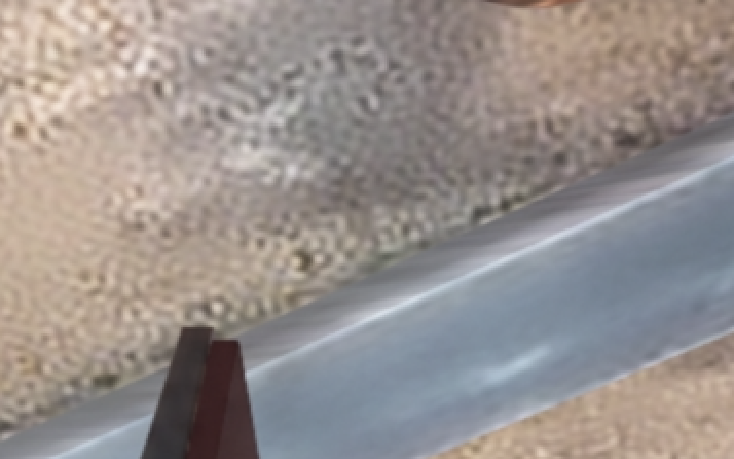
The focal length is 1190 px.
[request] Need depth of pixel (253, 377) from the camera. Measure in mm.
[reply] 249 mm.
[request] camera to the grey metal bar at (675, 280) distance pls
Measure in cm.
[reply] 23.3 cm.
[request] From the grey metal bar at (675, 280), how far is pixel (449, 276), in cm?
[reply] 4.5 cm.
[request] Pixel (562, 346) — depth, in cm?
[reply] 24.0 cm.
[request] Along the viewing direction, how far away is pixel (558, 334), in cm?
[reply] 23.9 cm.
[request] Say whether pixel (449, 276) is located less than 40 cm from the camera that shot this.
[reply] Yes.
